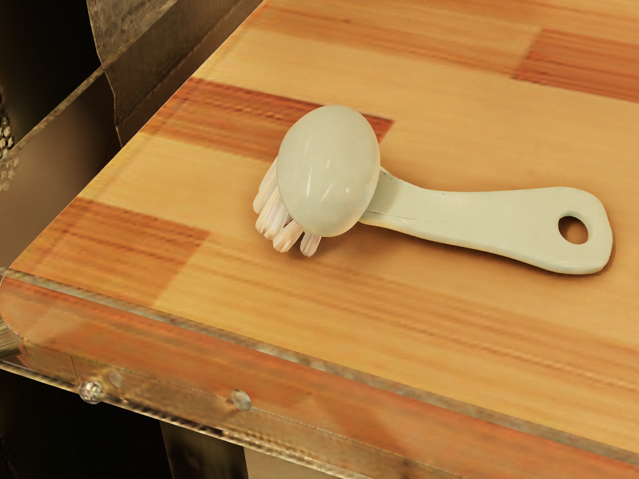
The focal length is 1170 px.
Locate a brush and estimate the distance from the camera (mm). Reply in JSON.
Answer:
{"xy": [341, 189], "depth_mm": 259}

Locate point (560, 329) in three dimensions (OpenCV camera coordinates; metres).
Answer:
(0.053, 0.020, 0.257)

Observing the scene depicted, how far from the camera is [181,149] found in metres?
0.316

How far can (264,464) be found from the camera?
0.289 m

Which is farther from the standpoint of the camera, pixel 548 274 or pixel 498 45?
pixel 498 45

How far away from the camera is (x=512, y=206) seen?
0.913 feet

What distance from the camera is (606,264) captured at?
272 mm

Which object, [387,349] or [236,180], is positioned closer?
[387,349]

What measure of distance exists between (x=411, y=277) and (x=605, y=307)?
44 millimetres

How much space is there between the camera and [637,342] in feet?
0.830

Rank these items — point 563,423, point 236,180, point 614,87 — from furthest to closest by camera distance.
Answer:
1. point 614,87
2. point 236,180
3. point 563,423

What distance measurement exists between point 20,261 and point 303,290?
2.80 inches

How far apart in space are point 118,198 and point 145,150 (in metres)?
0.020

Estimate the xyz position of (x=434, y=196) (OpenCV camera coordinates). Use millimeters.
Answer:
(27, -10, 281)

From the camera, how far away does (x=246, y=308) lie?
0.269 m

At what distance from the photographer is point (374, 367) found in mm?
253

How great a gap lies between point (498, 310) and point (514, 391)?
2.4 cm

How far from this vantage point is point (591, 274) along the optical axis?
270 mm
